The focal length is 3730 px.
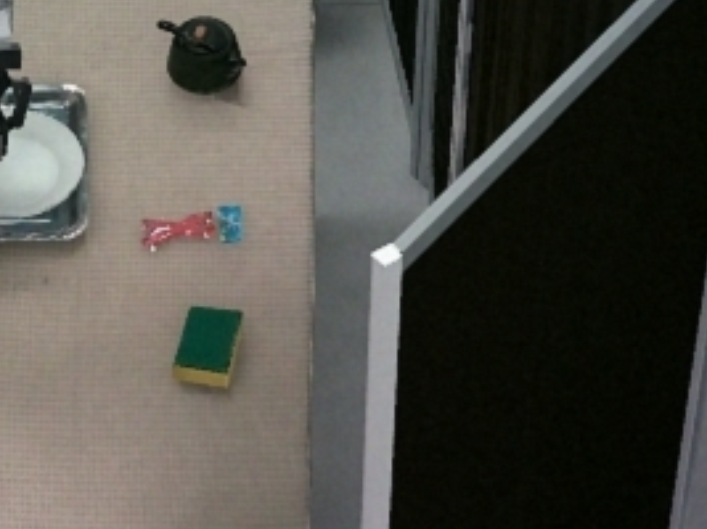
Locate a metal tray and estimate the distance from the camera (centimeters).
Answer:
(64, 101), 477.4 centimeters

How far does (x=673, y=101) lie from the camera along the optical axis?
371.2 cm

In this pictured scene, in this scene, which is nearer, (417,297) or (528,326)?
(417,297)

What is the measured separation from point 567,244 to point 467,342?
0.168 m

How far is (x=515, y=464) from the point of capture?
3859 mm

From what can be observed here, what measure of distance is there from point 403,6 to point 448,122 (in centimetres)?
62.0

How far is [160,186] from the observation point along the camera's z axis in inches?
184.82

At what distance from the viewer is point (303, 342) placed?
4.537 metres

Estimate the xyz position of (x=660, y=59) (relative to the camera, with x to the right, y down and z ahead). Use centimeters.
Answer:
(29.8, -19.9, 362.1)

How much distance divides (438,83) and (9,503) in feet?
4.127

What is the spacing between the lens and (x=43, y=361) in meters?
4.510

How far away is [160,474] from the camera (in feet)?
14.448

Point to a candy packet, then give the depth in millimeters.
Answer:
[223,223], 4651 millimeters

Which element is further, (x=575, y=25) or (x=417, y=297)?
(x=575, y=25)

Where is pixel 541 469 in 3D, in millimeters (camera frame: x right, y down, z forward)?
(198, 216, 3935)

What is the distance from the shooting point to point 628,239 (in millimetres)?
3803

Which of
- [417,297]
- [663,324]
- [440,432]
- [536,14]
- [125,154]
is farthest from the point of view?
[125,154]

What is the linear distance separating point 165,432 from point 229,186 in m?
0.397

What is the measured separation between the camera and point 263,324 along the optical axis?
179.32 inches
